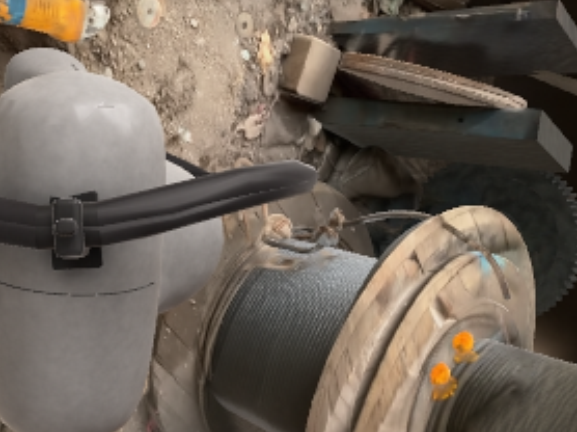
**Question:** Say whether the spot at (368, 183) sits closer to the lens than the wire rope spool @ (351, 381) does. Yes or no?
**Answer:** no

**Question:** the depth at the sand coloured block @ (314, 73) in feet?
**Answer:** ~5.1 feet

**Question:** Which one is deeper in the image, the spot at (314, 133) or the spot at (98, 341)?
**Answer:** the spot at (314, 133)

**Question:** I need to know which is nearer the camera, the spot at (63, 327) or the spot at (285, 202).
**Answer:** the spot at (63, 327)

